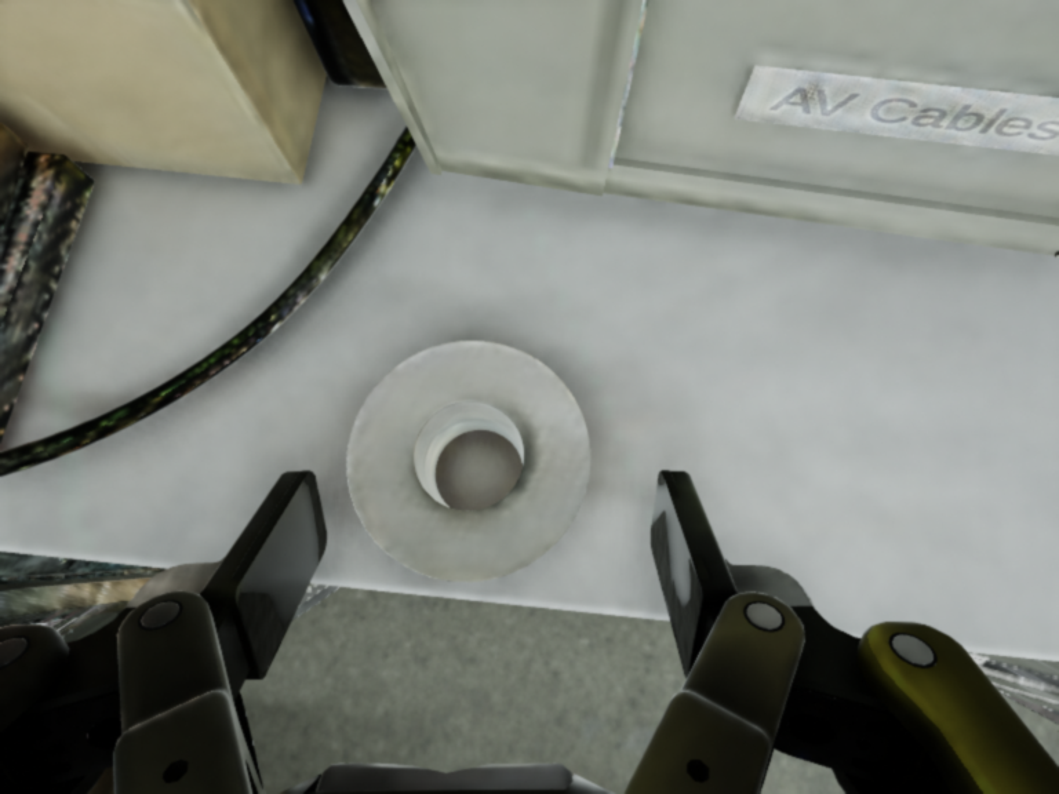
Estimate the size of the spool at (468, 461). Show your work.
Actual size ≈ 5.1 cm
Opposite edges: (346, 461), (589, 461)
Size in the image = 589 − 346 = 243 px
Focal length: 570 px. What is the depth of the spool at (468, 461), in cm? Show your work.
Distance from the camera = focal length × actual size ÷ size in the image = 570 × 5.1 ÷ 243 = 12.0 cm
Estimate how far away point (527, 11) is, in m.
0.10
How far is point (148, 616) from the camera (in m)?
0.09
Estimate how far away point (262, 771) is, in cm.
105.8
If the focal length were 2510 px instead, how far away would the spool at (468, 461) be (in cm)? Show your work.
Distance from the camera = focal length × actual size ÷ size in the image = 2510 × 5.1 ÷ 243 = 52.7 cm
